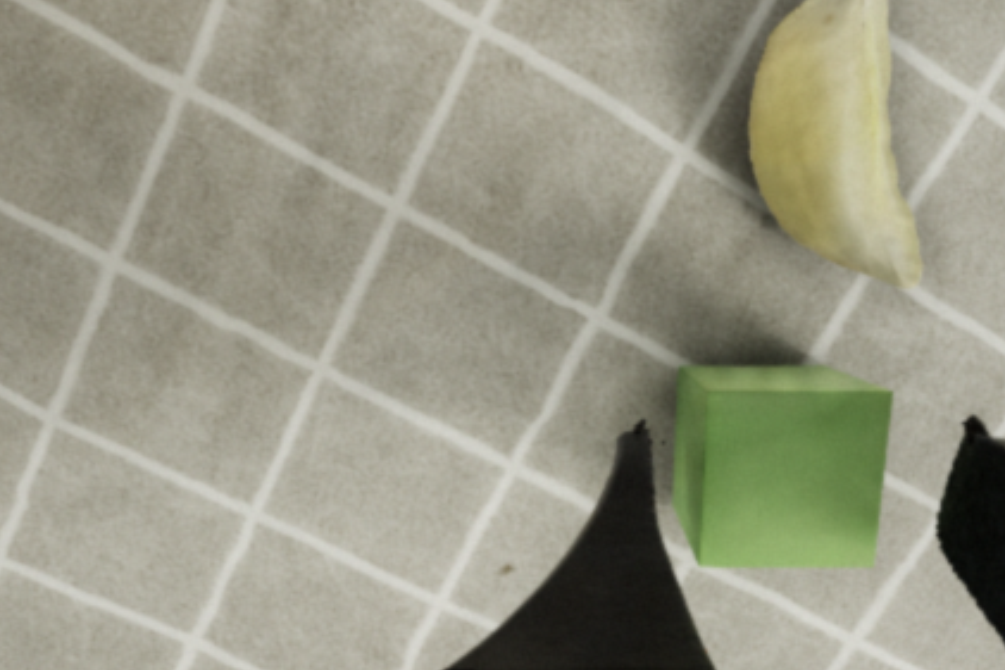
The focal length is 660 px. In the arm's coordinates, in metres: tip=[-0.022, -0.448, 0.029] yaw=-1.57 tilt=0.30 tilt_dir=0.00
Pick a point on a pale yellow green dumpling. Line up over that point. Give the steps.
Pale yellow green dumpling: pixel (820, 141)
Where the gripper would land: (752, 432)
Gap right in the image ≈ 0.002 m
Gap up in the image ≈ 0.058 m
Image right, in the arm's axes = (cos(yaw), sin(yaw)) = (cos(-1.57), sin(-1.57)) = (0.001, -1.000)
Image up, in the arm's axes = (-sin(yaw), cos(yaw)) = (1.000, 0.001)
Move = gap right × image right + gap up × image up = 0.002 × (0.001, -1.000) + 0.058 × (1.000, 0.001) = (0.058, -0.002) m
New position = tip + move = (-0.022, -0.448) + (0.058, -0.002) = (0.036, -0.450) m
Distance to move = √(0.058² + (-0.002)²) = 0.058 m
Lined up before moving (within 0.02 m)? 0.058 ≥ 0.02, so no
